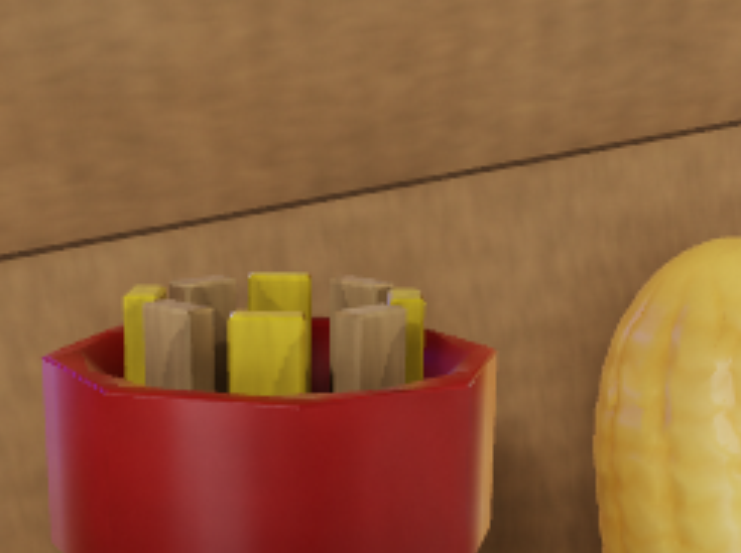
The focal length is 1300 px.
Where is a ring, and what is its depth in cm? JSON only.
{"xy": [421, 488], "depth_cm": 9.0}
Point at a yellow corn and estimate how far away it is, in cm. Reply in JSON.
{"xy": [727, 463], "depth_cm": 12.5}
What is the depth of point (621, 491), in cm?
13.4
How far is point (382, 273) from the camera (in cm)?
14.5
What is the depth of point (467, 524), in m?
0.094
